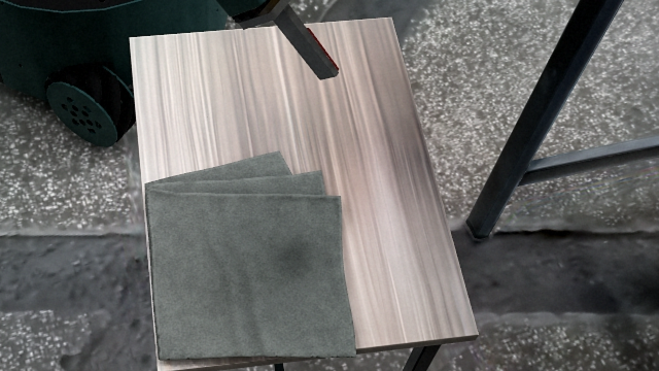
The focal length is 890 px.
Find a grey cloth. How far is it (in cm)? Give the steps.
Pixel: (227, 292)
Endpoints: (150, 267), (342, 251)
Size in the image = sqrt((342 - 150)**2 + (267 - 251)**2) = 193 px
Real size ~ 19.0 cm
Depth = focal length * real size / size in the image = 890 * 19.0 / 193 = 87.6 cm
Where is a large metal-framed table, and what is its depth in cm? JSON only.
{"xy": [518, 173], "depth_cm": 124.0}
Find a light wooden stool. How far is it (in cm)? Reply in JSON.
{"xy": [333, 120], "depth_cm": 97.3}
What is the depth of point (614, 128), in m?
1.533
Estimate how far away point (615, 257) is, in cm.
141.1
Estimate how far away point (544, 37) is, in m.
1.627
